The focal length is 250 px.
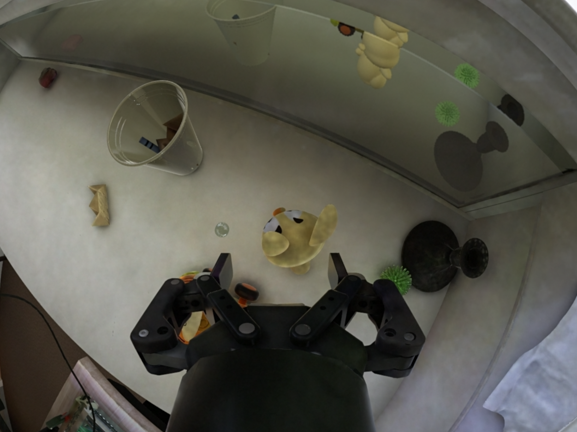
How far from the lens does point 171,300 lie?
0.13 m

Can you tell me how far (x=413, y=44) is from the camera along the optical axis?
0.12 m

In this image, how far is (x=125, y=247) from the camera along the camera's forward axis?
0.976 ft

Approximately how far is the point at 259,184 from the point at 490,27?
0.912 ft

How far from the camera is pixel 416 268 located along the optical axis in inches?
10.99

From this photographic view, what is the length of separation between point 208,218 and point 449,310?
32.9cm

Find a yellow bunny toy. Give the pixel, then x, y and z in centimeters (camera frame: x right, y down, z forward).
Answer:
[301, 231], at (1.0, 1.3, 19.9)

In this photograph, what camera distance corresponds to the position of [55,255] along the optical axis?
0.972ft

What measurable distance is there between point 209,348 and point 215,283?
0.05 m

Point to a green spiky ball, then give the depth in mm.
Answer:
(403, 278), 252 mm

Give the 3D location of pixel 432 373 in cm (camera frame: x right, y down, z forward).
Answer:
(17.2, 18.8, 22.4)

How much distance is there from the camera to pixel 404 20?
0.10 metres

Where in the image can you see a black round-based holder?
(431,242)

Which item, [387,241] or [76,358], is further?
[76,358]

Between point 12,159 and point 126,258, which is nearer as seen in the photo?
point 126,258

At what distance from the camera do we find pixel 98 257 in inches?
11.65

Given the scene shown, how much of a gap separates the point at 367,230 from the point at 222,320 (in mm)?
228

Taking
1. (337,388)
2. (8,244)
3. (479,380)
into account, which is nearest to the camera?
(337,388)

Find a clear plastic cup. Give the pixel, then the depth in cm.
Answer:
[152,96], 22.3 cm

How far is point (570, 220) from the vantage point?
0.353ft

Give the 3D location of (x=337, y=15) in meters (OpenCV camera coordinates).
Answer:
(0.031, -0.128, 0.123)
